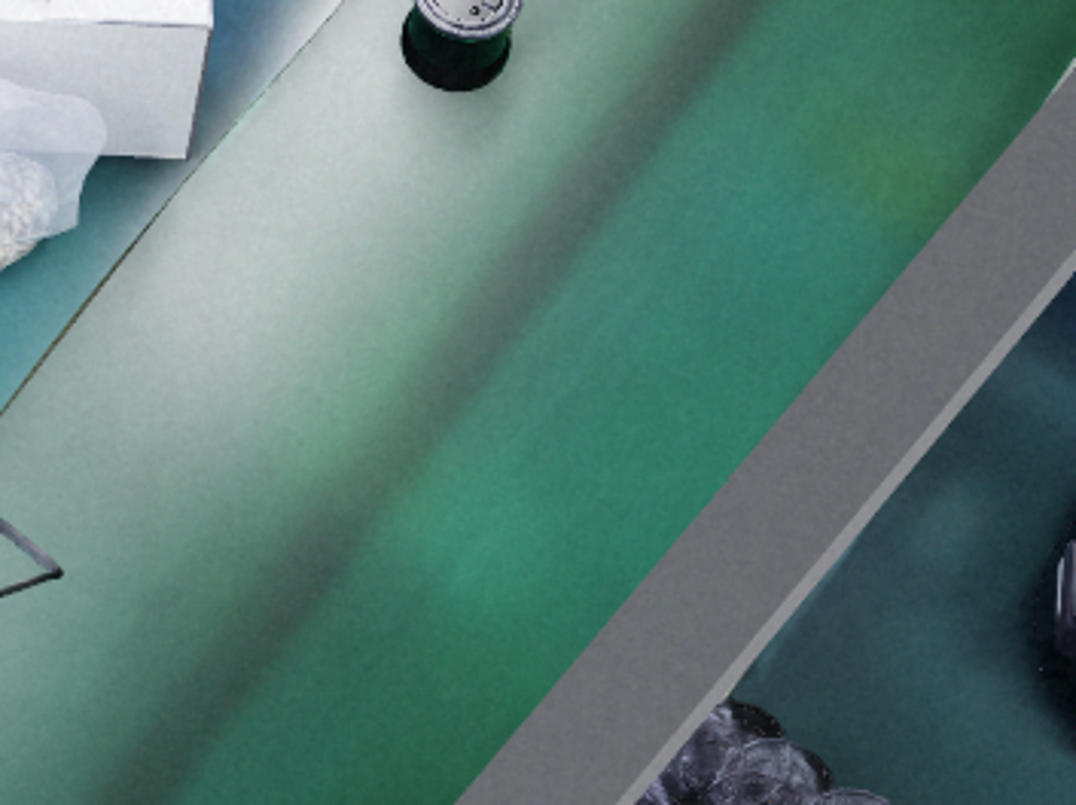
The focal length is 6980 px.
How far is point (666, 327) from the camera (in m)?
4.389
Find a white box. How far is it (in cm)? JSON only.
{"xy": [59, 35], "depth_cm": 429.7}
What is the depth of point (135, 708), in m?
4.233
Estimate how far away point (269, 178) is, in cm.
442.9
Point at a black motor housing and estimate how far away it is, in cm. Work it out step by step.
Pixel: (449, 25)
Edge pixels: (415, 3), (508, 29)
Span in pixels = √((508 - 415)² + (29 - 3)²) = 97 px
Real span ≈ 6.1 cm
Distance from the camera = focal length · real span / span in pixels = 6980 · 6.1 / 97 = 438.9 cm
